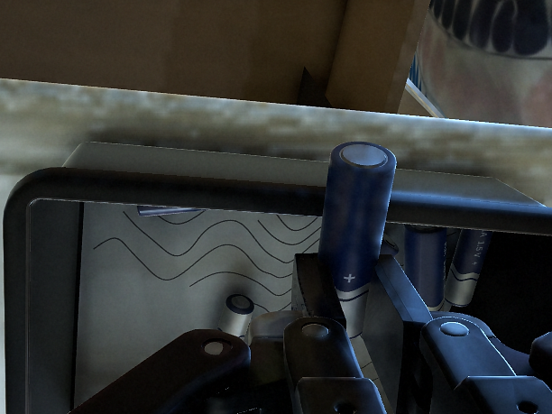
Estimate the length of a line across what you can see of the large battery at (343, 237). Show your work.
True size ≈ 1.4 cm
Edges: (320, 233), (380, 244)
Apparent size = √((380 - 320)² + (244 - 233)²) = 61 px
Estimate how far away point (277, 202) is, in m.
0.174
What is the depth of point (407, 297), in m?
0.144
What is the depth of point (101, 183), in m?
0.164
